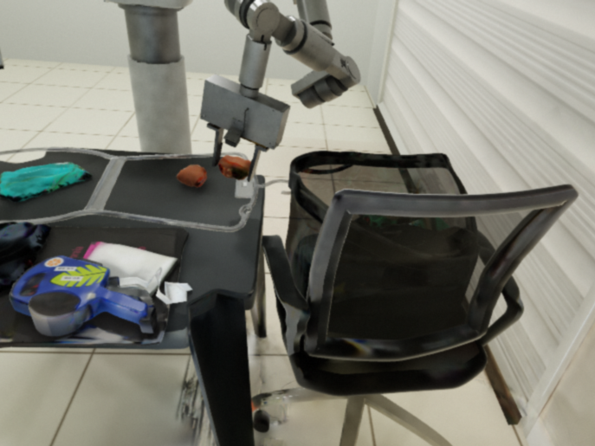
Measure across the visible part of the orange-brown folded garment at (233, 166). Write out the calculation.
True size ≈ 6.9 cm
Edge pixels: (218, 163), (248, 170)
Size in the image = √((248 − 218)² + (170 − 163)²) = 31 px
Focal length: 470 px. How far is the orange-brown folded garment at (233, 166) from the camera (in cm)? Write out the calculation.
Depth = focal length × true size / size in the image = 470 × 6.9 / 31 = 104.6 cm
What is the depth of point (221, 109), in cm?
91.9
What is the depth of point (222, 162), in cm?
100.7
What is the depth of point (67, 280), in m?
0.76
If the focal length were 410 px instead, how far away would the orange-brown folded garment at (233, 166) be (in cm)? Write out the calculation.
Depth = focal length × true size / size in the image = 410 × 6.9 / 31 = 91.3 cm
